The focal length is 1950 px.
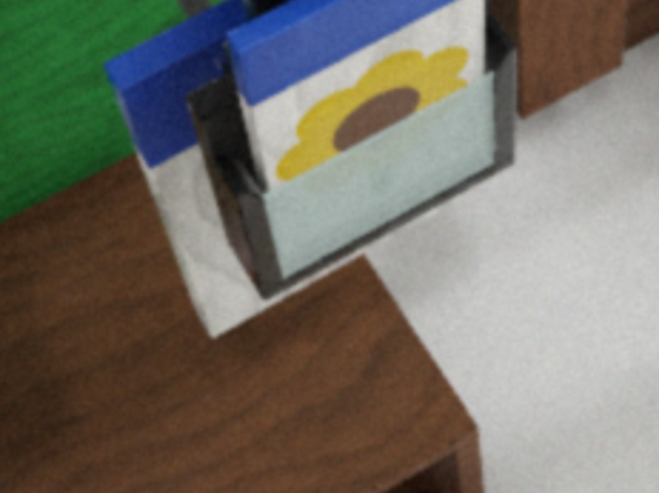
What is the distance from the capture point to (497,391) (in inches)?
16.54

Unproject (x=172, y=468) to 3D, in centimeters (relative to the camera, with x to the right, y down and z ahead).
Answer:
(-2.8, 3.9, 34.9)

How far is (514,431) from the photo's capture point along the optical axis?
0.416 m

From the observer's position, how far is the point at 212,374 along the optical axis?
357 mm

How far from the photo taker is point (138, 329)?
0.363m

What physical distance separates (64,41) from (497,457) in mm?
135

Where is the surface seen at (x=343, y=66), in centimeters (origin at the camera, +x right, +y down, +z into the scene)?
(0.2, -2.0, 21.5)

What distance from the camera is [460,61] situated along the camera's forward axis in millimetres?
229

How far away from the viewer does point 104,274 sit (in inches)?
14.51

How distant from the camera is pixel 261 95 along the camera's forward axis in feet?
0.690

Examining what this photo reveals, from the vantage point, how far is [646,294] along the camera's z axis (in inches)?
16.82

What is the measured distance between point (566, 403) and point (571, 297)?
0.025 m
